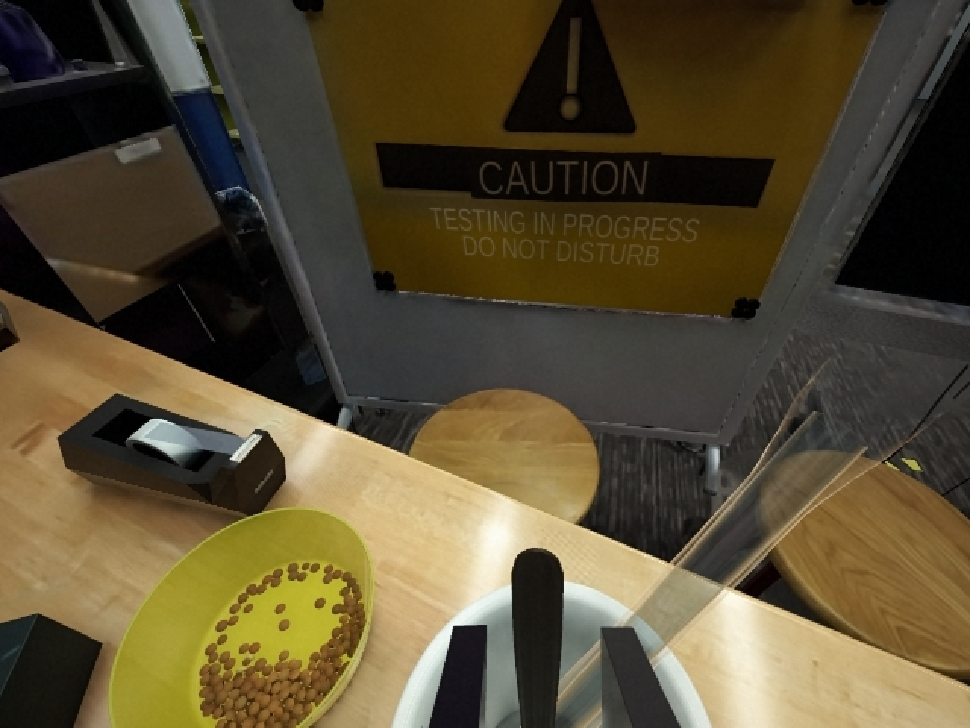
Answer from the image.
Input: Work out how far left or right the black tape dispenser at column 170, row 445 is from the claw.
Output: Left by 24.1 cm.
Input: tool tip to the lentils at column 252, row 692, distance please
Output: 22.8 cm.
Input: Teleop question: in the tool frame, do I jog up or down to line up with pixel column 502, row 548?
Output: Down.
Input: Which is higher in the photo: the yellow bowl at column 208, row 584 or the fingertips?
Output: The yellow bowl at column 208, row 584.
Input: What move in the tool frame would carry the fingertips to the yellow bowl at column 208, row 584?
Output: Left by 18.7 cm, down by 4.5 cm and forward by 16.9 cm.
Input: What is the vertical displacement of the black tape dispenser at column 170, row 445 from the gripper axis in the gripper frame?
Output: Up by 3.4 cm.
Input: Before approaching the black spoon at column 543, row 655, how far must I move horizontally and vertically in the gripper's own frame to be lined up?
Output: Right by 0.3 cm and down by 1.7 cm.
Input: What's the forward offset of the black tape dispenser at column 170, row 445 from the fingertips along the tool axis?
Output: 19.9 cm.
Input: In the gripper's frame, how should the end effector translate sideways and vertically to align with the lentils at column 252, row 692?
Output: Left by 14.6 cm and down by 9.1 cm.
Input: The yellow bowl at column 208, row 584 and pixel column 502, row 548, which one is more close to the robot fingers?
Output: Pixel column 502, row 548.
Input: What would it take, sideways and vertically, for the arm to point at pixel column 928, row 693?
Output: Right by 22.1 cm and down by 9.8 cm.
